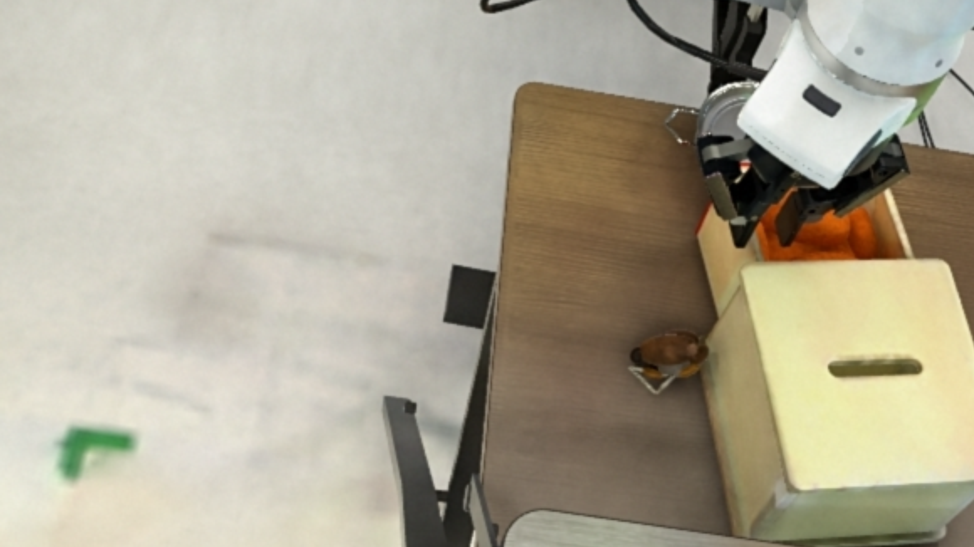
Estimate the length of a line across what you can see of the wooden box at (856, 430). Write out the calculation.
Actual size: about 18.9 cm
Edges: (845, 260), (864, 546)
Size in pixels = sqrt((864 - 845)^2 + (546 - 260)^2) = 287 px
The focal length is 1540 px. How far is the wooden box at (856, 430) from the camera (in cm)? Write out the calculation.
Distance from the camera = focal length * actual size / size in pixels = 1540 * 18.9 / 287 = 101.4 cm
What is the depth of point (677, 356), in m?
1.029
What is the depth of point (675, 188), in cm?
115.5
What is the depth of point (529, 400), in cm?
102.9
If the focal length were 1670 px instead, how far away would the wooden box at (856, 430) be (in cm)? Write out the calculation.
Distance from the camera = focal length * actual size / size in pixels = 1670 * 18.9 / 287 = 110.0 cm
